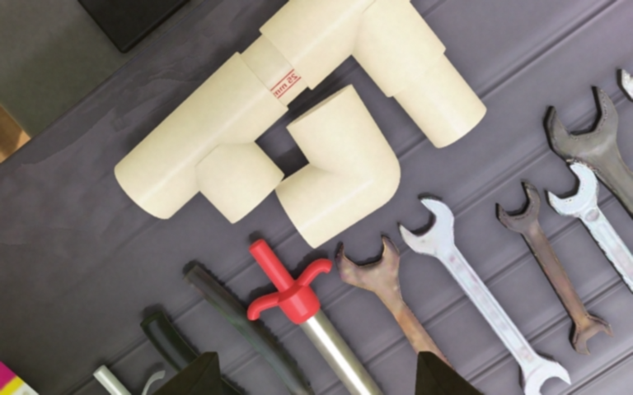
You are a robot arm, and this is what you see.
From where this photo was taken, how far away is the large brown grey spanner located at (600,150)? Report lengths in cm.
27.6 cm
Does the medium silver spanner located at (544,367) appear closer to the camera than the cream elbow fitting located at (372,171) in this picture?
no
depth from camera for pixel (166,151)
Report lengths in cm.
23.6 cm
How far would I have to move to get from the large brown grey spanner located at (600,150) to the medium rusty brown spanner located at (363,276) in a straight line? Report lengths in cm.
14.7 cm
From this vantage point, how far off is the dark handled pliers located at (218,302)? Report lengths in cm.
28.0 cm
